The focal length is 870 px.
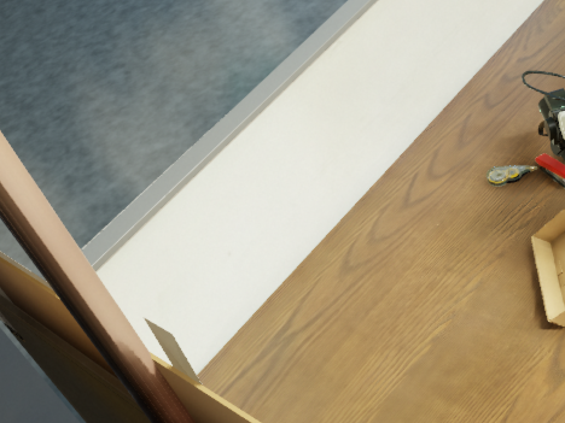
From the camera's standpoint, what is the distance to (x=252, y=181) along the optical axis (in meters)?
1.615

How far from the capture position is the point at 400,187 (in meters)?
1.862

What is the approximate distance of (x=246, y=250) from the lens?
5.449 feet

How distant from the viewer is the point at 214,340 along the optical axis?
1.671 meters

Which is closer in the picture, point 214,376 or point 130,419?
point 130,419

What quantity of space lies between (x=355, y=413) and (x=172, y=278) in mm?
397

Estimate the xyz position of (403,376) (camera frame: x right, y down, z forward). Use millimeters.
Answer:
(211, 289, 1522)

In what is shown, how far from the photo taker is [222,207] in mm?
1578

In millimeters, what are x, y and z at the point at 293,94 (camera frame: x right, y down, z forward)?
(21, -218, 1625)

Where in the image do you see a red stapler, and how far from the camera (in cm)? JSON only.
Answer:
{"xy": [555, 170], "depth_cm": 171.1}

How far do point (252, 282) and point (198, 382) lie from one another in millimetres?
837

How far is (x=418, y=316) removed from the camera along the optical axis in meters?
1.605

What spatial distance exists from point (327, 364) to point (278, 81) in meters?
0.526

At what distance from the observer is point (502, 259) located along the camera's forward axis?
164.0 centimetres

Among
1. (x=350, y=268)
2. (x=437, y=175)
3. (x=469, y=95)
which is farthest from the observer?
(x=469, y=95)

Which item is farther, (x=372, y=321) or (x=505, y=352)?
(x=372, y=321)

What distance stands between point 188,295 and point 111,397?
0.462 metres

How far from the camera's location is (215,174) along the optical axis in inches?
60.58
